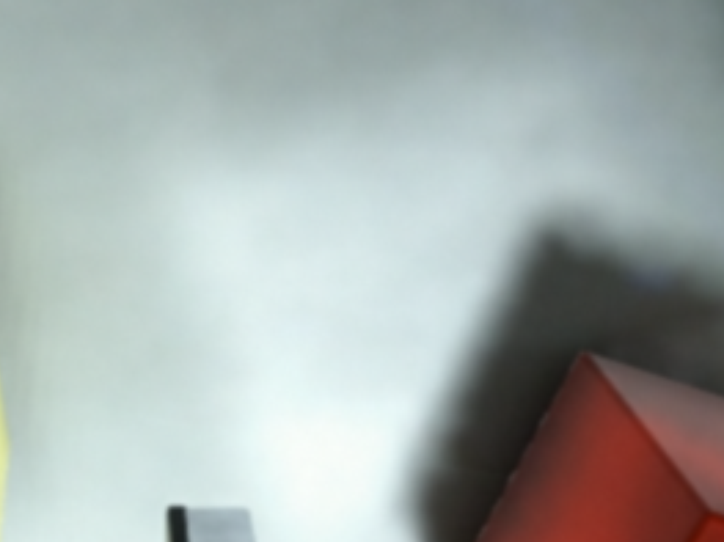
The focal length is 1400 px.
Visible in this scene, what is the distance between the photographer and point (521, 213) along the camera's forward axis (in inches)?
8.41

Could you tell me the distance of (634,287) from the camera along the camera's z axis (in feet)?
0.725

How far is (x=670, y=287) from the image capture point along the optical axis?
0.729 feet

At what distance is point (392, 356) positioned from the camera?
21.8 cm

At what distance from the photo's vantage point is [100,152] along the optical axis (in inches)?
7.81

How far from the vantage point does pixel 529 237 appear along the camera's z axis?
0.215 m

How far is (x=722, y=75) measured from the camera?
0.694 ft

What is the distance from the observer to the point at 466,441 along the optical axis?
22.6 centimetres

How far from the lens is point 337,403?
0.720ft
